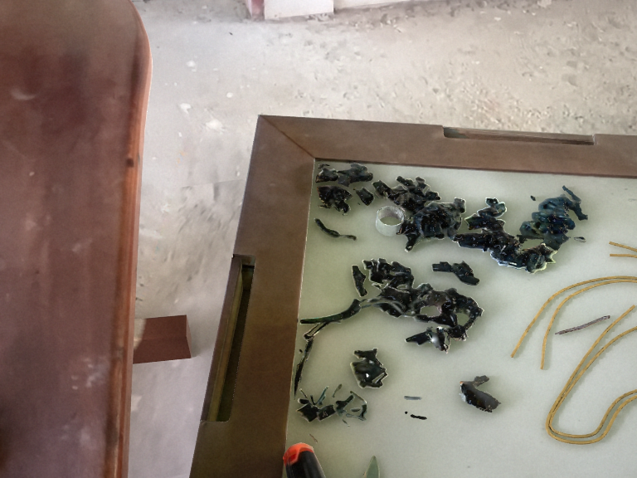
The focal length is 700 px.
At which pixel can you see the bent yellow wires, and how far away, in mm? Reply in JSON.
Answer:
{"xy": [597, 439], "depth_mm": 715}

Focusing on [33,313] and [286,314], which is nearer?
[33,313]

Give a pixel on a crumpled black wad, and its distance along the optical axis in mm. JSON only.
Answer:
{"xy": [434, 225], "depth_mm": 892}

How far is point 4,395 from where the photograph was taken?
2.007 feet

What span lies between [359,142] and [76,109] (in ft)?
1.279

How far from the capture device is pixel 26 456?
57.5 cm

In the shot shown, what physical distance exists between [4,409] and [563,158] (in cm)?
78.3

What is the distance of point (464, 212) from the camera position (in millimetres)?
928

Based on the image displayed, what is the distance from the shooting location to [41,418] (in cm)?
59.7

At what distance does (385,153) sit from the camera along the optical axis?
1002 mm

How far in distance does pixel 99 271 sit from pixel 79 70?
36.0cm

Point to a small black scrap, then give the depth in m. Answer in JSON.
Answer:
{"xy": [363, 378], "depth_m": 0.749}

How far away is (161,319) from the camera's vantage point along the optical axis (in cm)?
157.0

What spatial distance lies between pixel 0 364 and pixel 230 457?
234 mm

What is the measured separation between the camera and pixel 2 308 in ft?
2.211

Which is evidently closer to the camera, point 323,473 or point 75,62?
point 323,473

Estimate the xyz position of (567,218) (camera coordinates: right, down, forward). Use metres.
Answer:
(0.320, -0.026, 0.898)

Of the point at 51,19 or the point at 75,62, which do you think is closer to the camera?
the point at 75,62

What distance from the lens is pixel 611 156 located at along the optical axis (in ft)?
3.294

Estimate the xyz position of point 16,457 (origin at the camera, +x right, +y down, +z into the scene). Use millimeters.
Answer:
(-248, 179, 574)
